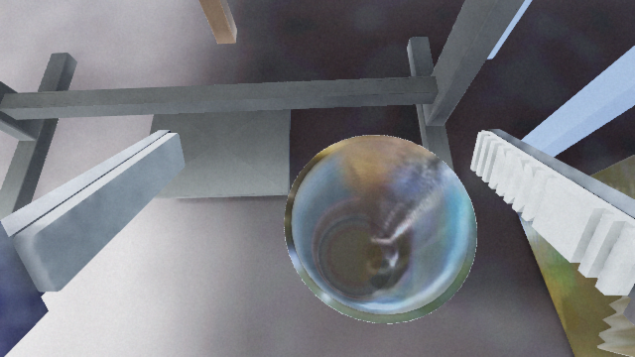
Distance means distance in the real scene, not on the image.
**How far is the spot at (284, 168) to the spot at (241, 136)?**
It's about 11.9 cm.

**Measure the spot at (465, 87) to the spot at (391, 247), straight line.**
Approximately 33.2 cm.

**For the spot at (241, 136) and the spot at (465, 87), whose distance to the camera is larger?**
The spot at (241, 136) is deeper.

